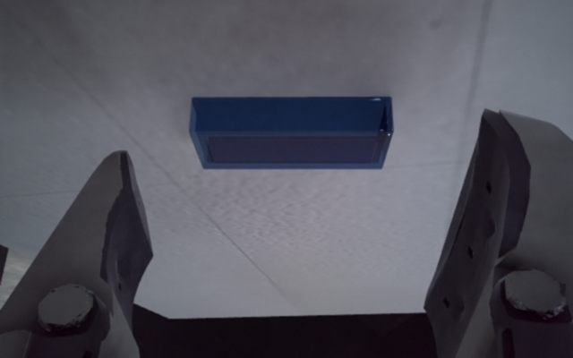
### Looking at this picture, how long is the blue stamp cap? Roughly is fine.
That's around 0.05 m.

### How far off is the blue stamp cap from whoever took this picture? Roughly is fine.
About 0.13 m from the camera.

